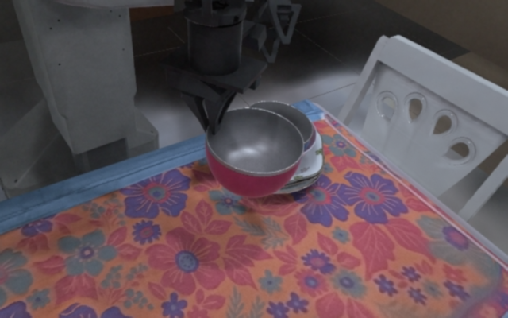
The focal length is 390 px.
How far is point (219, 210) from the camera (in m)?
0.647
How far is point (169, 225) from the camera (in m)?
0.615
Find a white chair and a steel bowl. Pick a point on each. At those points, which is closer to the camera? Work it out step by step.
White chair: pixel (479, 129), depth ~ 77.4 cm
Steel bowl: pixel (275, 153), depth ~ 53.6 cm
Depths: 53.6 < 77.4
Closer: steel bowl
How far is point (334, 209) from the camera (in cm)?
68.0
